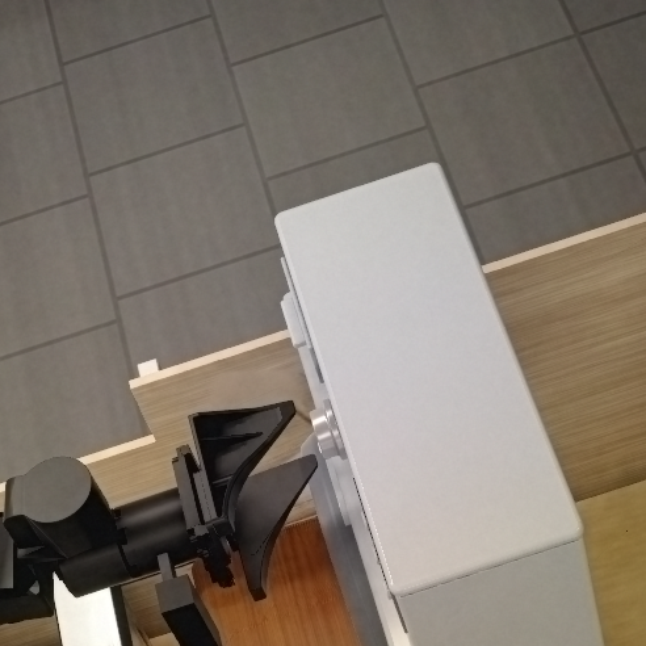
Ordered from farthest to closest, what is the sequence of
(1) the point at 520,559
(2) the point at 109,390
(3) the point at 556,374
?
(2) the point at 109,390 > (3) the point at 556,374 > (1) the point at 520,559

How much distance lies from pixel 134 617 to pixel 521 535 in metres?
0.751

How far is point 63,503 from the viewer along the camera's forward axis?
143.5 cm

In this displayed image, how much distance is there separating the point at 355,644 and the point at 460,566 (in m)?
0.549

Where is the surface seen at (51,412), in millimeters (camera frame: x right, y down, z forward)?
(-448, 149, 3281)

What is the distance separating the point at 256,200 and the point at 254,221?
0.156 feet

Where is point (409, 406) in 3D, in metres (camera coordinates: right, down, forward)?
(0.064, 0.062, 1.476)

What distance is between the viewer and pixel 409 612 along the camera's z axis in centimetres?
140.7

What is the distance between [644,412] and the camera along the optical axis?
2.015 m

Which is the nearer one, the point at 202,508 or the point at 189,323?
the point at 202,508

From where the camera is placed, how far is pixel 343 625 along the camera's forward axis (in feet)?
6.322

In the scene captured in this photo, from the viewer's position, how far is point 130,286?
341.3 centimetres

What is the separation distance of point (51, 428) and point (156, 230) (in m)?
0.429

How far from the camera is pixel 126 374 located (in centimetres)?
329.7

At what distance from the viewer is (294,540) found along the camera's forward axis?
199.8 cm

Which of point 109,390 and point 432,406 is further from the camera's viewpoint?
point 109,390

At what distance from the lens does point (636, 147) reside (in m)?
3.367
